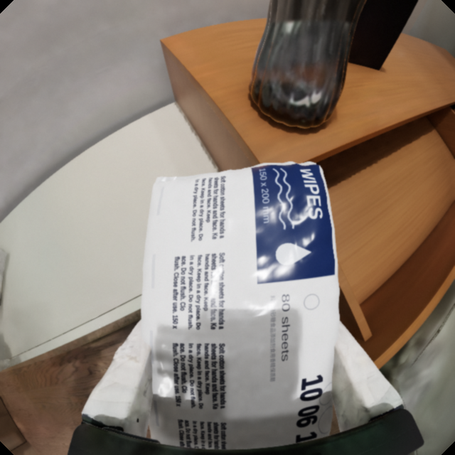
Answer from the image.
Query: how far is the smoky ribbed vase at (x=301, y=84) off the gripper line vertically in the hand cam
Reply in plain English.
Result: Approximately 143 millimetres up.
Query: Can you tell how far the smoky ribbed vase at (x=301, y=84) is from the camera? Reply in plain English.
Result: It's about 141 millimetres away.
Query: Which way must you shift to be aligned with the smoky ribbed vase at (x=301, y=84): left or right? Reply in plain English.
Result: Right!
